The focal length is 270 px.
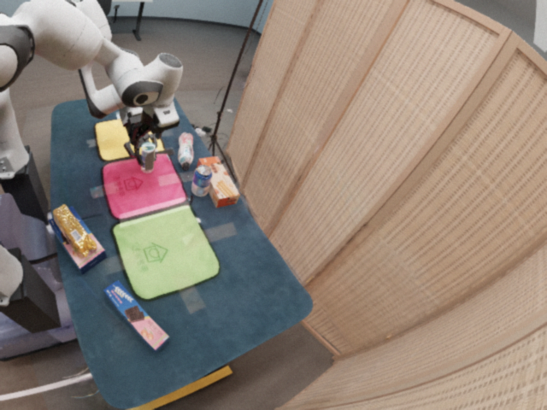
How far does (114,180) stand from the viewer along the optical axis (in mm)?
863

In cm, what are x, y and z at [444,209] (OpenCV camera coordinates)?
(57.0, 1.6, 76.5)

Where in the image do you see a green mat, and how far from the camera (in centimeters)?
(165, 275), 72.6 centimeters

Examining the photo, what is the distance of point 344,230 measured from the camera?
3.597ft

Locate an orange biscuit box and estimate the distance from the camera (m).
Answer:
[220,196], 0.942 m

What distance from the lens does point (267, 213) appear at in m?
1.765

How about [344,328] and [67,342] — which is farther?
[344,328]

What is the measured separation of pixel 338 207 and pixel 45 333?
136.1cm

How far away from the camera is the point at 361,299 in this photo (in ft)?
3.777

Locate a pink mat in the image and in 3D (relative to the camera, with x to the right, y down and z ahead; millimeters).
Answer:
[124, 178], at (-554, -97, 885)

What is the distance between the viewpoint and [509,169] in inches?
22.67

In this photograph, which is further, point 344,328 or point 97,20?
point 344,328

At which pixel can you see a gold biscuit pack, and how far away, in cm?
(77, 231), 60.0 cm

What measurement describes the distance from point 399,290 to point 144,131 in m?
1.131

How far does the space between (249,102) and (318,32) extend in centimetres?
82.2

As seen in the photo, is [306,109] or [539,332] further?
[306,109]

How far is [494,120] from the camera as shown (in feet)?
1.830

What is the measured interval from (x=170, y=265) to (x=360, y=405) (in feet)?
2.302

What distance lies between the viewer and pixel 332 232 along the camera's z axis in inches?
46.01

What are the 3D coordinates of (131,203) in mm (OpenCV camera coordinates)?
(-490, -4, 833)

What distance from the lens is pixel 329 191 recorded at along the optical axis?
3.942 feet
